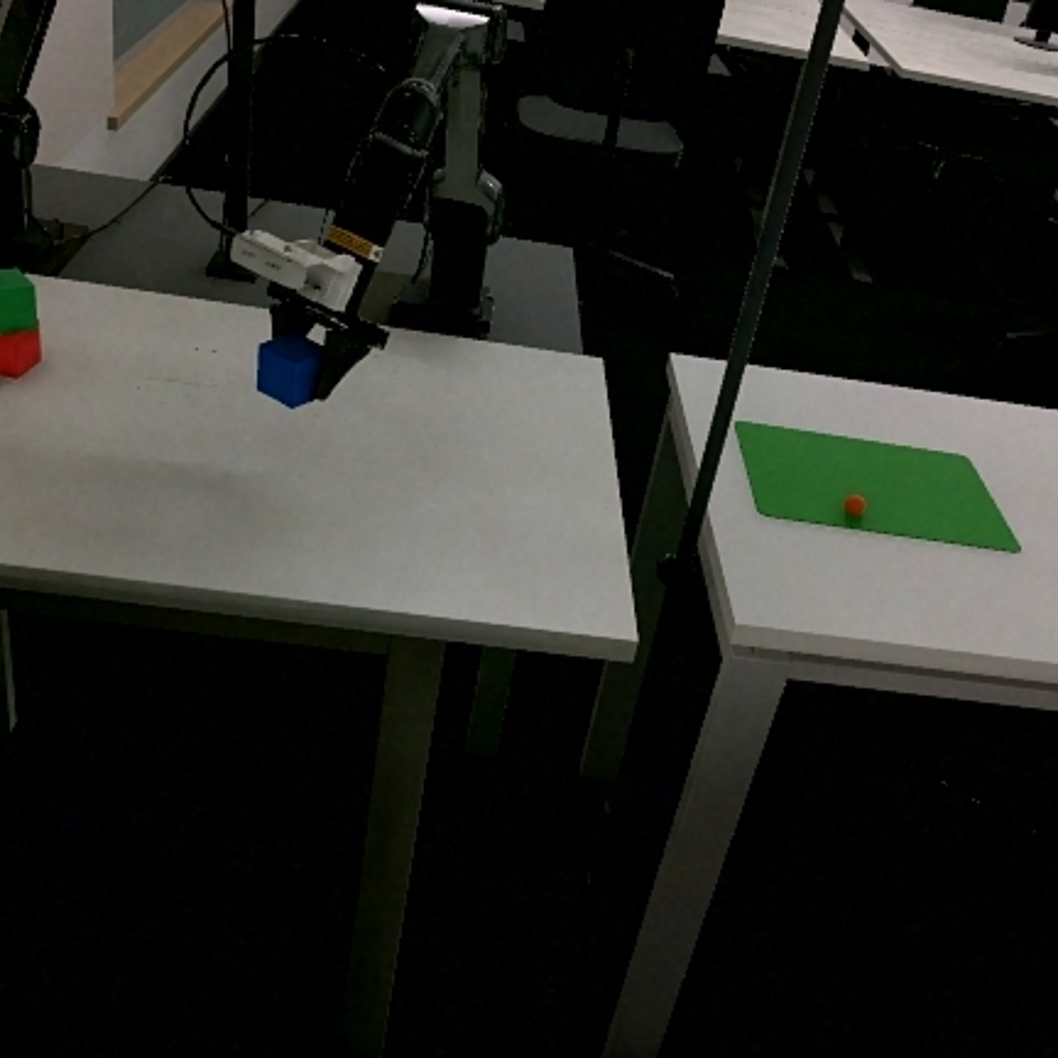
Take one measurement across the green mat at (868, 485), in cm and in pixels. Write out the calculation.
Actual size ~ 30.1 cm
Edge pixels: (744, 467), (996, 505)
Size in the image = sqrt((996 - 744)**2 + (505 - 467)**2) = 255 px
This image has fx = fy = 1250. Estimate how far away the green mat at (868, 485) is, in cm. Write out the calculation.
Depth = focal length * actual size / size in the image = 1250 * 30.1 / 255 = 147.5 cm
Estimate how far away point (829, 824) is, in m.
1.947
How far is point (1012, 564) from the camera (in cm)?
134.7
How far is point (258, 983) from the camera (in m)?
1.608
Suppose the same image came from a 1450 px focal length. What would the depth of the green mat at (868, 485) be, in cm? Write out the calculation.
Depth = focal length * actual size / size in the image = 1450 * 30.1 / 255 = 171.2 cm
